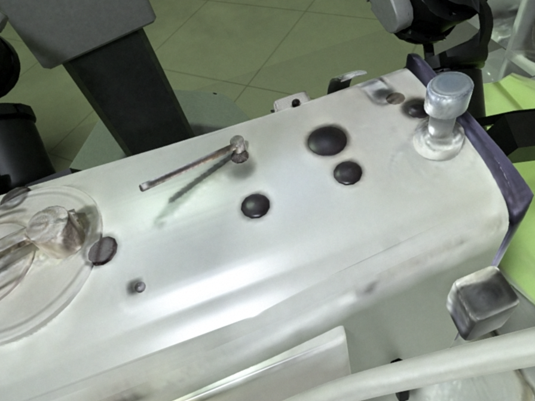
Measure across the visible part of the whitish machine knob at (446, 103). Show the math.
Physical span ≈ 2.9 cm
Opposite edges: (433, 159), (455, 71)
Span in the image = √((455 - 433)² + (159 - 71)²) = 91 px
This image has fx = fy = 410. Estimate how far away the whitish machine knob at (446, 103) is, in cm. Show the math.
Depth = focal length × physical span / span in the image = 410 × 2.9 / 91 = 13.1 cm
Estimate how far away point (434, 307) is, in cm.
17.9
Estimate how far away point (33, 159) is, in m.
0.315
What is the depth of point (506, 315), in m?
0.151
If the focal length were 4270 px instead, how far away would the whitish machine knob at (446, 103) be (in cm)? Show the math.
Depth = focal length × physical span / span in the image = 4270 × 2.9 / 91 = 136.1 cm
